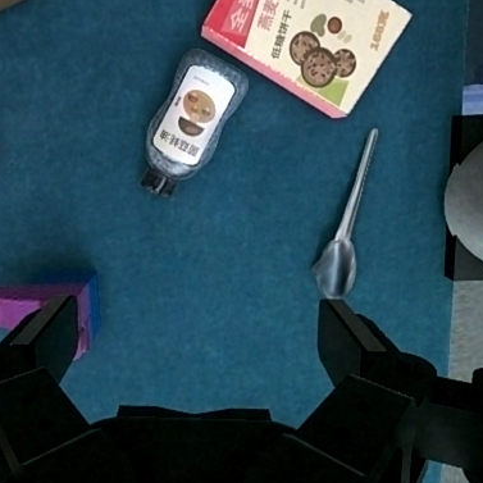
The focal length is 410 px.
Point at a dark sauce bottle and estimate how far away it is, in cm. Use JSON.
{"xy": [203, 90], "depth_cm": 37.6}
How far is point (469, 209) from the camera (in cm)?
39.0
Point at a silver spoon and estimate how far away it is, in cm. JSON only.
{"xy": [326, 272], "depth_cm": 42.9}
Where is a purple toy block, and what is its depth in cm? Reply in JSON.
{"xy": [89, 337], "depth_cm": 40.3}
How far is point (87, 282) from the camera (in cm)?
40.9
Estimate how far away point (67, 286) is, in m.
0.40
